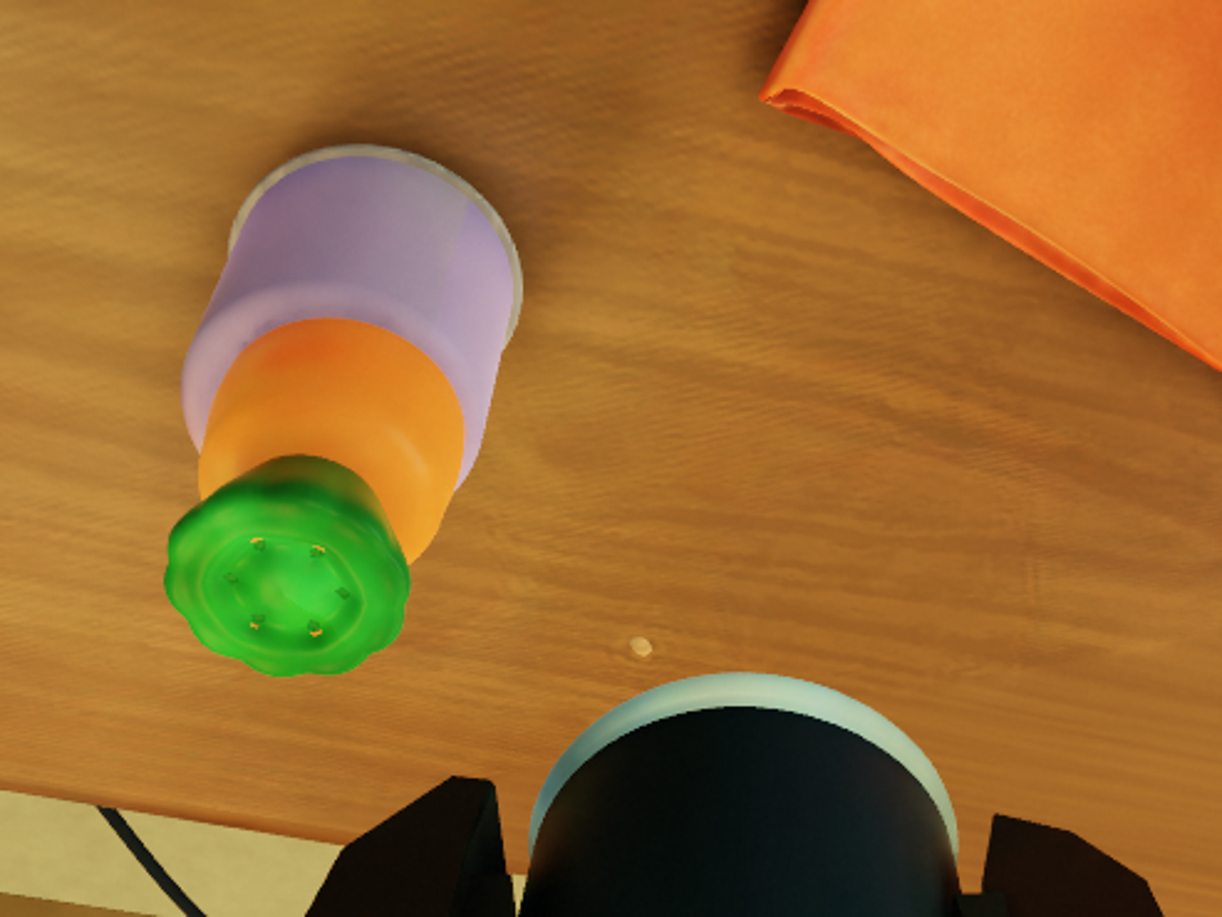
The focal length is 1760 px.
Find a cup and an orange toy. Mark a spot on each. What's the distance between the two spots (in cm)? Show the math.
Cup: at (318, 258), depth ≈ 25.7 cm
Orange toy: at (417, 457), depth ≈ 24.2 cm
Difference in the image plane ≈ 3.4 cm
Depth difference = 25.7 - 24.2 = 1.5 cm
Distance = √(difference in the image plane² + depth difference²) = √(3.4² + 1.5²) = 3.7 cm
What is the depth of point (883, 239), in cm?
29.7
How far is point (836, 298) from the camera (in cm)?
30.4
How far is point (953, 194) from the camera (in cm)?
28.5
